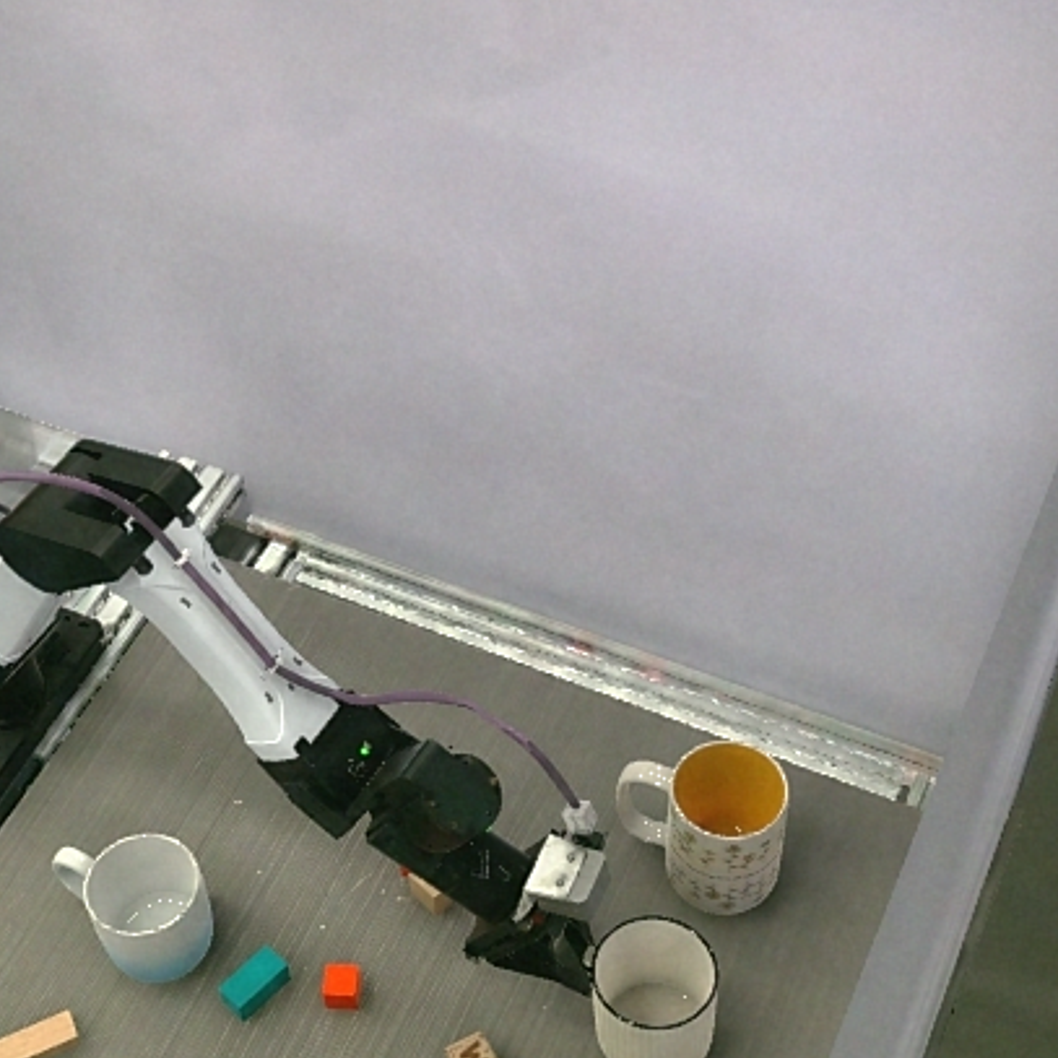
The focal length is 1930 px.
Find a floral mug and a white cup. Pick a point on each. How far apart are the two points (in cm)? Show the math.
Floral mug: at (705, 786), depth: about 149.8 cm
White cup: at (661, 986), depth: about 145.3 cm
Difference across the image: about 15.1 cm
Depth difference = 149.8 - 145.3 = 4.5 cm
Straight-line distance = sqrt(difference across the image^2 + depth difference^2) = sqrt(15.1^2 + 4.5^2) = 15.8 cm
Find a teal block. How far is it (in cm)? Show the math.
Position in the image: (248, 994)
Opposite edges: (230, 1008), (280, 958)
Span in pixels = sqrt((280 - 230)^2 + (1008 - 958)^2) = 71 px
Real span: about 5.3 cm
Distance = focal length * real span / span in pixels = 1930 * 5.3 / 71 = 144.1 cm
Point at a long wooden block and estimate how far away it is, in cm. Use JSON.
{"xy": [29, 1038], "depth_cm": 145.6}
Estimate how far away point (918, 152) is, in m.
1.197
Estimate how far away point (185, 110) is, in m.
1.481
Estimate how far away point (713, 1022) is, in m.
1.392
